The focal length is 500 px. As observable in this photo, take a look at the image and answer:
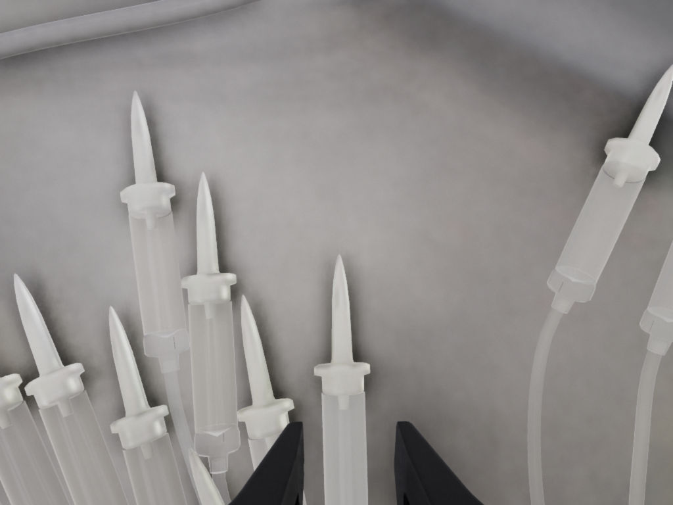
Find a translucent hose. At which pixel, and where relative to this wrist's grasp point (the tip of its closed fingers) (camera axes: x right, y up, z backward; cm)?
(96,27), offset (-7.1, 10.7, -2.6)

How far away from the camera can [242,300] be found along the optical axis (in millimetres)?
139

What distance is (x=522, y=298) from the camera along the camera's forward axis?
14.6cm

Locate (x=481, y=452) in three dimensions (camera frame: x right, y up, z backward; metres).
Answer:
(0.041, -0.057, -0.140)

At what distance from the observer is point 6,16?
6.28 inches

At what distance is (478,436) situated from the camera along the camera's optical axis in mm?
141

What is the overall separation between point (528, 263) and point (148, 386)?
11.7 centimetres

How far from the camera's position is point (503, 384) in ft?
0.47

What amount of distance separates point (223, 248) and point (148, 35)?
0.07 metres

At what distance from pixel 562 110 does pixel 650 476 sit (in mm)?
109

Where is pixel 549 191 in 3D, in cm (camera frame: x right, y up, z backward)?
(6.5, 1.9, -15.1)

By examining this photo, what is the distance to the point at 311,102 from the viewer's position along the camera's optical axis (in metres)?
0.15

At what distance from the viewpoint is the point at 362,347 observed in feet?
0.47

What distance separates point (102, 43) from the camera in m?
0.16
